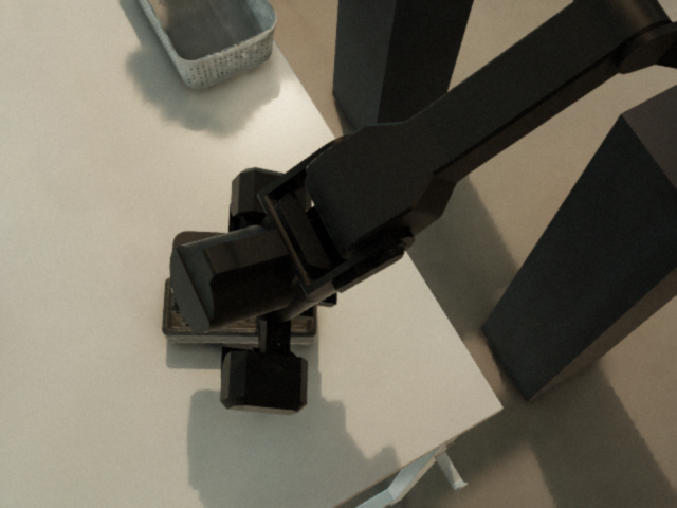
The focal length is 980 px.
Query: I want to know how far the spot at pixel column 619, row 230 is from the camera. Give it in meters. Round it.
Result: 1.03 meters.
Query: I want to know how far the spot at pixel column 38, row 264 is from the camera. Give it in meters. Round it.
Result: 0.84 meters.
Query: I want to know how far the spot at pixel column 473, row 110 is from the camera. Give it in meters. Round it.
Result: 0.56 meters.
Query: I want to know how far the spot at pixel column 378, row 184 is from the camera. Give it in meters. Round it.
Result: 0.58 meters.
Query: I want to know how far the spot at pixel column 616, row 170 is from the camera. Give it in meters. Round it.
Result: 0.98 meters.
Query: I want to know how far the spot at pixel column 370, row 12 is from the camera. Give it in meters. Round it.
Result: 1.39 meters.
